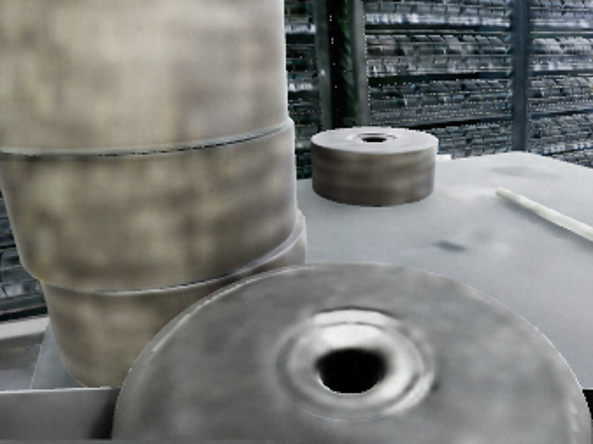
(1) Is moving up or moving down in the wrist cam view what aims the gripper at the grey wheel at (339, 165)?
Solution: In the wrist camera image, pointing straight at the grey wheel at (339, 165) requires the gripper to move up.
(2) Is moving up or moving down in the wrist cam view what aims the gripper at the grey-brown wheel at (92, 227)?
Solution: In the wrist camera image, pointing straight at the grey-brown wheel at (92, 227) requires the gripper to move up.
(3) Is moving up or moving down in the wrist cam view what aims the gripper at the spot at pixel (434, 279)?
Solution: In the wrist camera image, pointing straight at the spot at pixel (434, 279) requires the gripper to move up.
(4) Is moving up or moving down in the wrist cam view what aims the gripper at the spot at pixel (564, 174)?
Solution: In the wrist camera image, pointing straight at the spot at pixel (564, 174) requires the gripper to move up.
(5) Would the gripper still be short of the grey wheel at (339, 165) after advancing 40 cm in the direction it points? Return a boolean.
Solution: False
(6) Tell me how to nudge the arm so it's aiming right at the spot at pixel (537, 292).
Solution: Getting the TCP in line with the spot at pixel (537, 292) takes 9.0 cm right and 1.0 cm up.
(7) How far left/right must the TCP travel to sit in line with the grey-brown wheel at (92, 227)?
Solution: The sideways correction needed to align the end effector with the grey-brown wheel at (92, 227) is 6.8 cm left.
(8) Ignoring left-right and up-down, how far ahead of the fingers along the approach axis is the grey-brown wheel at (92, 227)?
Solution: The axial distance from the jaws to the grey-brown wheel at (92, 227) is 1.3 cm.
